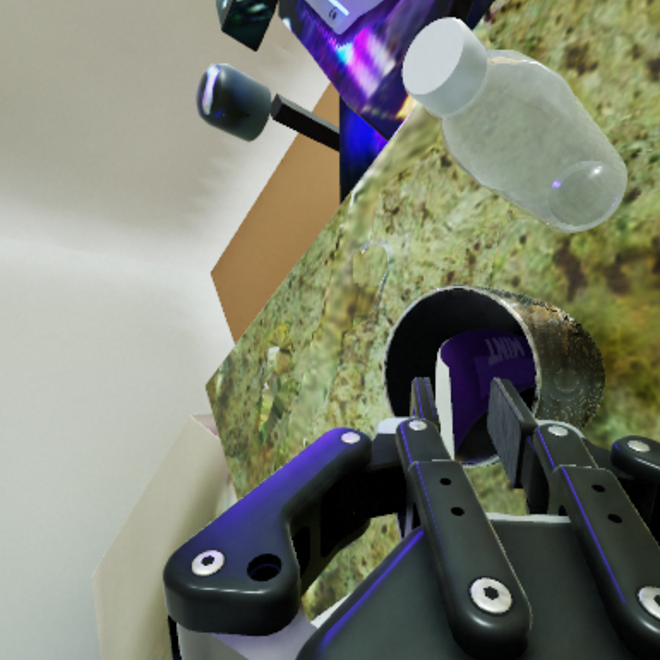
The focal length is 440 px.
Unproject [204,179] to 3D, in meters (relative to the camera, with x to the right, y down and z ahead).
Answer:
(-0.503, -0.646, 1.913)

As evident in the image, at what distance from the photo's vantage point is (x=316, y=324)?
427mm

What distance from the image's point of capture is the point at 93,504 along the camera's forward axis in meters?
1.394

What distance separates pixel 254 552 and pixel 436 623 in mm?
33

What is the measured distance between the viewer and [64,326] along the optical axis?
1716 millimetres

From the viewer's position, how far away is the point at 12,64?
137.7cm

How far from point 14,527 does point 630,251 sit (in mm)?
1527

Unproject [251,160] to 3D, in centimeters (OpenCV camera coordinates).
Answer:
(-31.2, -73.6, 191.6)

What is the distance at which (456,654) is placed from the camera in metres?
0.064

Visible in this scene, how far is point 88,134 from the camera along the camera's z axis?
161.0 centimetres

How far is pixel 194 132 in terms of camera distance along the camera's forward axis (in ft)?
5.685

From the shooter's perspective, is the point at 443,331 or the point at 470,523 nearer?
the point at 470,523

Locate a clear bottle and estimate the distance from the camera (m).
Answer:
(558,139), 0.165 m

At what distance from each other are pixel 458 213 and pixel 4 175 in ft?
6.037

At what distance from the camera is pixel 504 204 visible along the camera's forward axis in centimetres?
28.8

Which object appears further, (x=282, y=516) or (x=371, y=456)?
(x=371, y=456)

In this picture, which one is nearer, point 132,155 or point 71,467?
point 71,467

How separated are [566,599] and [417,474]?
3.4 centimetres
